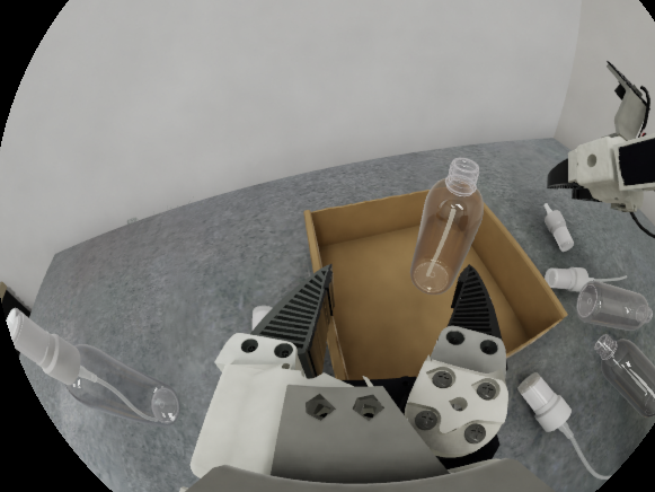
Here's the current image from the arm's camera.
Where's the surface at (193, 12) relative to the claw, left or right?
left

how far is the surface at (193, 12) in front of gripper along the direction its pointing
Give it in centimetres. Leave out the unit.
12.9

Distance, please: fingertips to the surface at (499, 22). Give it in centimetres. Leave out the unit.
39.3

